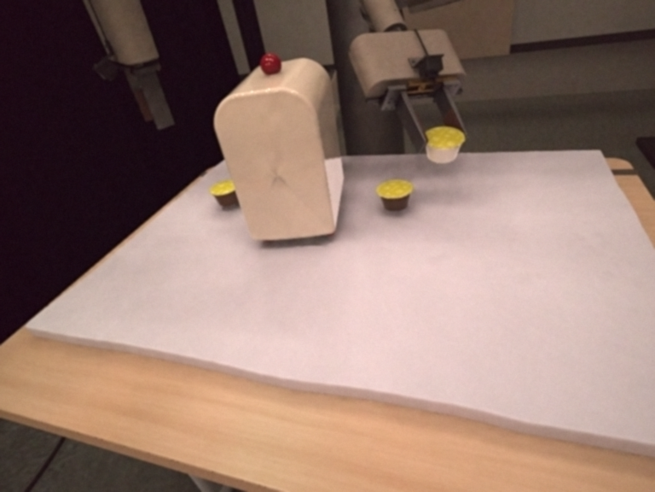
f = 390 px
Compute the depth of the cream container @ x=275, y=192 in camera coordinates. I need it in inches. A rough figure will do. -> Around 19 in.
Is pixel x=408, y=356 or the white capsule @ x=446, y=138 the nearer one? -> The closer one is pixel x=408, y=356.
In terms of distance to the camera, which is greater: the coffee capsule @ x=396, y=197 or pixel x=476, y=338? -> The coffee capsule @ x=396, y=197, by depth.
